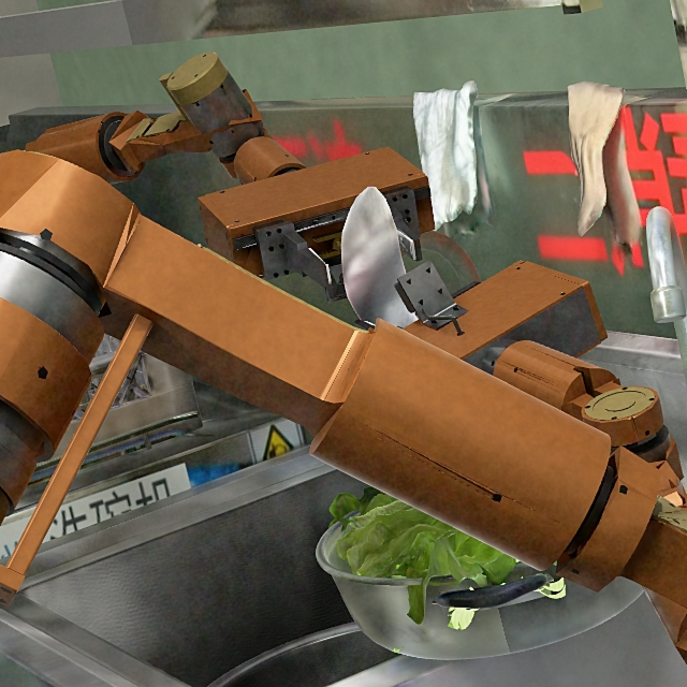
From the camera's viewpoint, the farther of the white cloth near (452, 129) and the spot at pixel (530, 457) is the white cloth near (452, 129).
The spot at pixel (222, 564) is farther from the camera than the spot at pixel (84, 292) by 4 feet.
The beige cloth near (599, 120) has a depth from the camera of 6 feet.
Comparing how far the spot at pixel (380, 327) and the spot at pixel (278, 523) are from the camera, the farther is the spot at pixel (278, 523).
The spot at pixel (669, 229) lies at roughly 5 feet from the camera.
